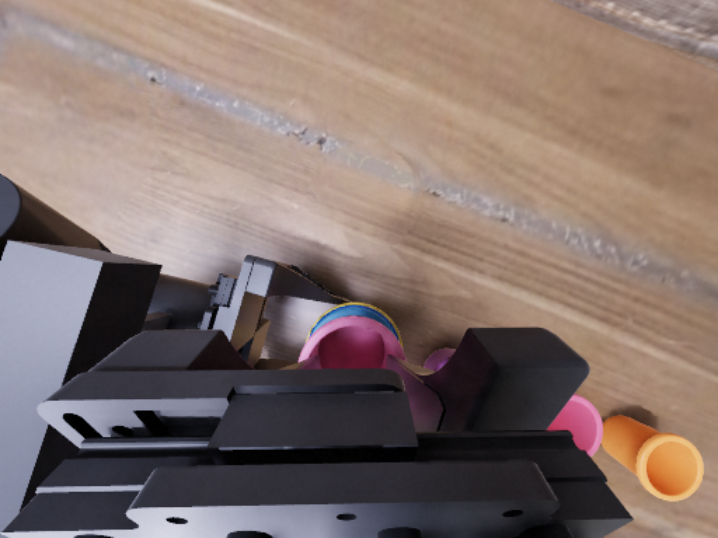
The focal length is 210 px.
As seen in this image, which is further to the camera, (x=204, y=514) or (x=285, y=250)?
(x=285, y=250)

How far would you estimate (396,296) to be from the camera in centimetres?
23.3

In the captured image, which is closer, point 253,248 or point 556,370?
point 556,370

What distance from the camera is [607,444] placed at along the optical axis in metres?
0.221

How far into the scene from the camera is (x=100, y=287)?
68mm

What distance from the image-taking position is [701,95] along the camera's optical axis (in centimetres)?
24.3

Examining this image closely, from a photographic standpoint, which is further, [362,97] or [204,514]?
[362,97]

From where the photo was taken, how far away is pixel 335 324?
138 millimetres

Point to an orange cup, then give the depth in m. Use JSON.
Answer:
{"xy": [642, 444], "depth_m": 0.194}

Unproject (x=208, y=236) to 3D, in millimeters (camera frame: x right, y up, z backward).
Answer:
(-166, 36, -232)

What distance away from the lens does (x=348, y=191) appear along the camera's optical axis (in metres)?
0.235

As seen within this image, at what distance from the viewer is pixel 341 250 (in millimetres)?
233

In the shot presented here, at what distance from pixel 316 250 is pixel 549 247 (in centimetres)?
26.1

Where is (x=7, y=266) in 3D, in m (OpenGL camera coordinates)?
(-0.105, 0.001, -0.063)

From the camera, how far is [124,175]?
232 mm

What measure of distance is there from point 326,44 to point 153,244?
0.296 metres

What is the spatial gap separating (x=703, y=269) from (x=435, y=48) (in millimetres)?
395

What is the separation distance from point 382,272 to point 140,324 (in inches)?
7.39
